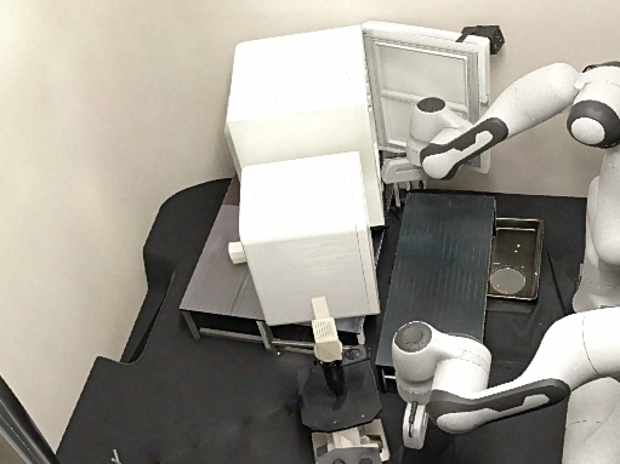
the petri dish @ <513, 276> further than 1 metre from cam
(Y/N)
Y.
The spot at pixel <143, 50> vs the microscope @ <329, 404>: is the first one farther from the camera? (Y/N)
Y.
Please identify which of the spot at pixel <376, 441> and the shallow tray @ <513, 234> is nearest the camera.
The spot at pixel <376, 441> is nearer.
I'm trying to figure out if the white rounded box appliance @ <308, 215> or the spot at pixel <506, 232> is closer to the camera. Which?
The white rounded box appliance @ <308, 215>, by the look of it.
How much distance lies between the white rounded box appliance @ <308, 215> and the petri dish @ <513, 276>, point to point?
My estimate is 0.74 metres.
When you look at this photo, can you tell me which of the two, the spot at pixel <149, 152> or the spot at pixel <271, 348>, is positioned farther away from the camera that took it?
That's the spot at pixel <149, 152>.
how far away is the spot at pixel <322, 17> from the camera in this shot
Depth: 2.18 metres.
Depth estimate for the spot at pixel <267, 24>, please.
2.25 metres, roughly.
